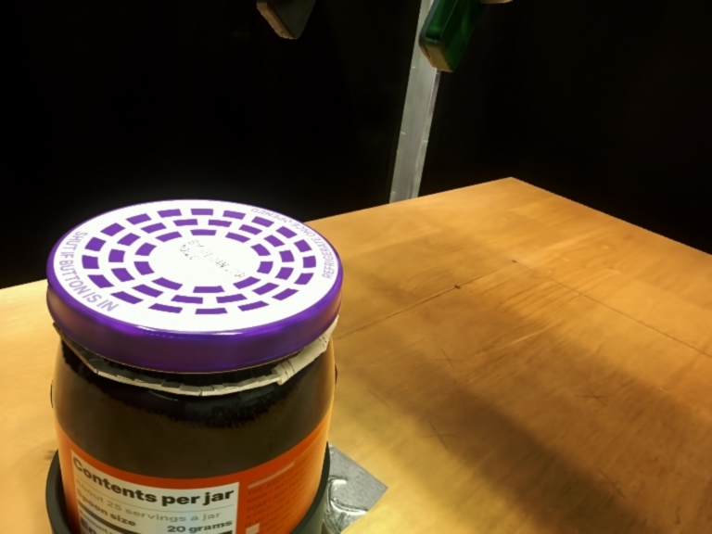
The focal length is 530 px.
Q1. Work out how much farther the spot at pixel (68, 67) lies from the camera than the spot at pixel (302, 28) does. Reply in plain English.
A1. The spot at pixel (68, 67) sits deeper in the scene than the spot at pixel (302, 28), by 348 mm.

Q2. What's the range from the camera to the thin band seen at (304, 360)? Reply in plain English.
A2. Looking through the camera, the thin band seen at (304, 360) is about 121 mm away.

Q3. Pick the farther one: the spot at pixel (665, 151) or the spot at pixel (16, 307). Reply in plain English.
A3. Of the spot at pixel (665, 151) and the spot at pixel (16, 307), the more remote from the camera is the spot at pixel (665, 151).

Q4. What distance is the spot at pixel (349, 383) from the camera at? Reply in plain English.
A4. The picture puts the spot at pixel (349, 383) at a depth of 296 mm.

